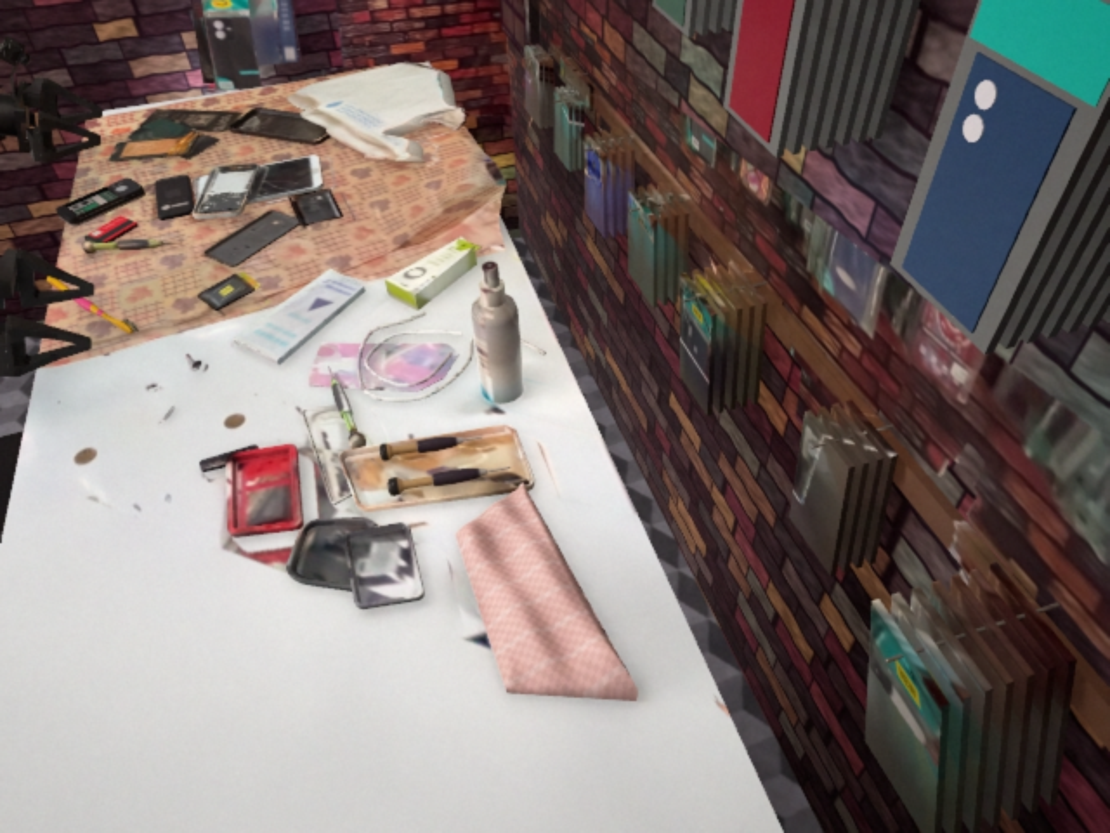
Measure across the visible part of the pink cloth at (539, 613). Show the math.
Actual span ≈ 9.2 cm
Endpoints: (489, 641), (582, 590)
Span in the image = √((582 - 489)² + (641 - 590)²) = 106 px
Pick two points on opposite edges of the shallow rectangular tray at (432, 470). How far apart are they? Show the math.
Actual span ≈ 18.3 cm
Endpoints: (348, 483), (525, 456)
Span in the image = √((525 - 348)² + (483 - 456)²) = 179 px
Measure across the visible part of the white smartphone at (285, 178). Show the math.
Actual span ≈ 10.4 cm
Endpoints: (255, 184), (322, 171)
Span in the image = √((322 - 255)² + (184 - 171)²) = 68 px
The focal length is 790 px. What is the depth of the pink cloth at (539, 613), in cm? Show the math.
Distance = focal length · actual span / span in the image = 790 · 9.2 / 106 = 68.6 cm
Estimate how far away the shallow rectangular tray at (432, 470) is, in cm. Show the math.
Distance = focal length · actual span / span in the image = 790 · 18.3 / 179 = 80.8 cm
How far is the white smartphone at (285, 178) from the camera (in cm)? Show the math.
Distance = focal length · actual span / span in the image = 790 · 10.4 / 68 = 120.8 cm
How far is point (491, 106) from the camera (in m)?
2.162
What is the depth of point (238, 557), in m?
0.760
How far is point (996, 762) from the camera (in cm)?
64.7
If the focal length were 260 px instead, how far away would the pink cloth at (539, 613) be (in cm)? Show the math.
Distance = focal length · actual span / span in the image = 260 · 9.2 / 106 = 22.6 cm
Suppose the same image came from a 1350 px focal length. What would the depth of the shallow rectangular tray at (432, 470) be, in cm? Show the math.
Distance = focal length · actual span / span in the image = 1350 · 18.3 / 179 = 138.0 cm
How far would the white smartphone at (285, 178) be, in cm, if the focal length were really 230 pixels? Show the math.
Distance = focal length · actual span / span in the image = 230 · 10.4 / 68 = 35.2 cm
